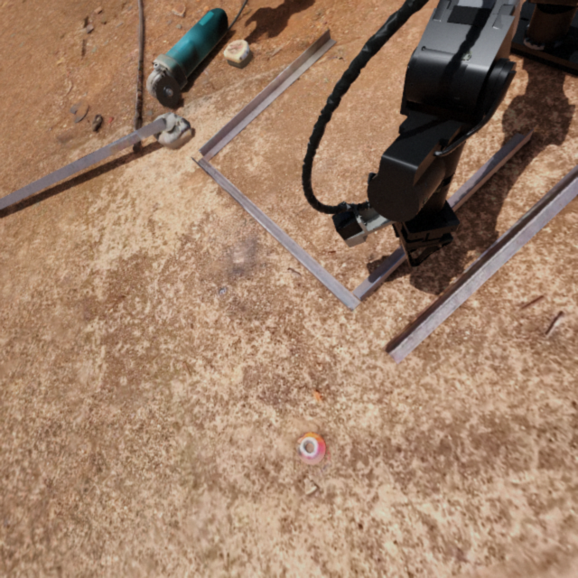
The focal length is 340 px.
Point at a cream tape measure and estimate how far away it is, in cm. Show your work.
Location: (236, 52)
Endpoints: (226, 60), (249, 49)
Span in the image = √((249 - 226)² + (60 - 49)²) = 25 px
True span ≈ 6.8 cm
Depth = focal length × true span / span in the image = 340 × 6.8 / 25 = 92.5 cm
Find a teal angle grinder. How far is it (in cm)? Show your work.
Location: (209, 33)
Endpoints: (153, 97), (217, 8)
Span in the image = √((217 - 153)² + (97 - 8)²) = 110 px
True span ≈ 29.6 cm
Depth = focal length × true span / span in the image = 340 × 29.6 / 110 = 91.5 cm
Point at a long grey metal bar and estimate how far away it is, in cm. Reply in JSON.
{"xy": [141, 135], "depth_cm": 83.7}
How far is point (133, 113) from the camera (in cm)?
95.7
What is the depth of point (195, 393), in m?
0.614
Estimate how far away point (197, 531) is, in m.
0.534
